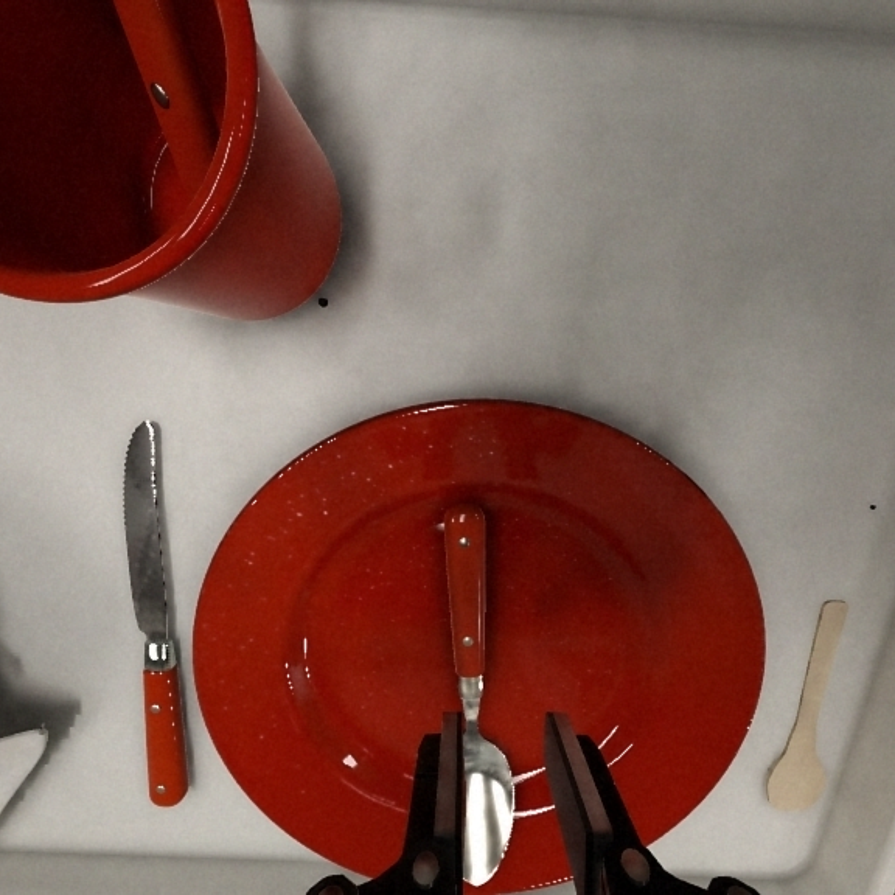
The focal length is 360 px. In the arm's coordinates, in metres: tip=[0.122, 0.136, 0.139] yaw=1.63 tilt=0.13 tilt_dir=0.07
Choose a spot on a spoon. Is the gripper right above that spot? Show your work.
Spoon: pixel (468, 558)
Going straight down, the gripper lands at: (487, 618)
Error right in the picture ≈ -0.011 m
Error up in the picture ≈ 0.038 m
Picture right, in the arm's axes = (cos(yaw), sin(yaw)) = (cos(1.63), sin(1.63)) = (-0.059, 0.998)
Picture up, in the arm's axes = (-sin(yaw), cos(yaw)) = (-0.998, -0.059)
Move = error right × picture right + error up × picture up = -0.011 × (-0.059, 0.998) + 0.038 × (-0.998, -0.059) = (-0.037, -0.013) m
Goal = tip + move = (0.122, 0.136) + (-0.037, -0.013) = (0.085, 0.123) m
Distance to move = √((-0.037)² + (-0.013)²) = 0.039 m
Lined up (within 0.02 m)? 0.039 ≥ 0.02, so no
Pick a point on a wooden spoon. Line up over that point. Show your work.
Wooden spoon: pixel (799, 763)
Going straight down, the gripper lands at: (487, 618)
Error right in the picture ≈ 0.174 m
Error up in the picture ≈ -0.091 m
Picture right, in the arm's axes = (cos(yaw), sin(yaw)) = (cos(1.63), sin(1.63)) = (-0.059, 0.998)
Picture up, in the arm's axes = (-sin(yaw), cos(yaw)) = (-0.998, -0.059)
Move = error right × picture right + error up × picture up = 0.174 × (-0.059, 0.998) + (-0.091) × (-0.998, -0.059) = (0.081, 0.179) m
Goal = tip + move = (0.122, 0.136) + (0.081, 0.179) = (0.203, 0.315) m
Distance to move = √(0.081² + 0.179²) = 0.196 m
Lined up already (within 0.02 m)? 0.196 ≥ 0.02, so no
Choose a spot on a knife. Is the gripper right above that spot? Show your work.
Knife: pixel (163, 751)
Going straight down, the gripper lands at: (487, 618)
Error right in the picture ≈ -0.167 m
Error up in the picture ≈ -0.073 m
Picture right, in the arm's axes = (cos(yaw), sin(yaw)) = (cos(1.63), sin(1.63)) = (-0.059, 0.998)
Picture up, in the arm's axes = (-sin(yaw), cos(yaw)) = (-0.998, -0.059)
Move = error right × picture right + error up × picture up = -0.167 × (-0.059, 0.998) + (-0.073) × (-0.998, -0.059) = (0.083, -0.162) m
Goal = tip + move = (0.122, 0.136) + (0.083, -0.162) = (0.205, -0.026) m
Distance to move = √(0.083² + (-0.162)²) = 0.182 m
Lined up (within 0.02 m)? 0.182 ≥ 0.02, so no
